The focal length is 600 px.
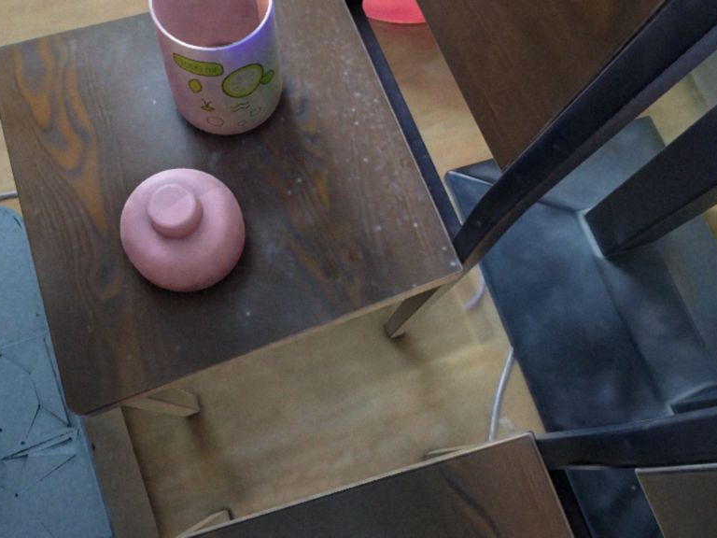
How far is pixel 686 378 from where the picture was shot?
925 mm

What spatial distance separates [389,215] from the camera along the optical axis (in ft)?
1.90

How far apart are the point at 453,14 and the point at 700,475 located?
0.34 metres

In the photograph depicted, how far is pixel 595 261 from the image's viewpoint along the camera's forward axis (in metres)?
0.97

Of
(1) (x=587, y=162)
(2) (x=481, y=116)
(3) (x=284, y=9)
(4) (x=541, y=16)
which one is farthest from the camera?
(1) (x=587, y=162)

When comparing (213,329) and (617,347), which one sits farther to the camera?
(617,347)

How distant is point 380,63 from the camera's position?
657mm

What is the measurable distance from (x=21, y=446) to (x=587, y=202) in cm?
88.2

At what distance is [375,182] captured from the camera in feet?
1.93

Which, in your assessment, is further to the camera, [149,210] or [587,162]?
[587,162]

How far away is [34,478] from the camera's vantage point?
2.128ft

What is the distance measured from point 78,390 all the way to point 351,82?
39.4cm

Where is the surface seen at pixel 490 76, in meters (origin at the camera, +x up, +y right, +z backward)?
(0.137, 0.093, -0.432)

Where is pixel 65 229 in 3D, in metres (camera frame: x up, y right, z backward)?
(0.037, -0.272, -0.542)

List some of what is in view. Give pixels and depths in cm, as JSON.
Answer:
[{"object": "pink lid", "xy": [181, 242], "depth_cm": 49.1}]

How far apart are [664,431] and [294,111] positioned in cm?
42.3

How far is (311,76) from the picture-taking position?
0.62m

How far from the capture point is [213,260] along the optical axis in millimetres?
503
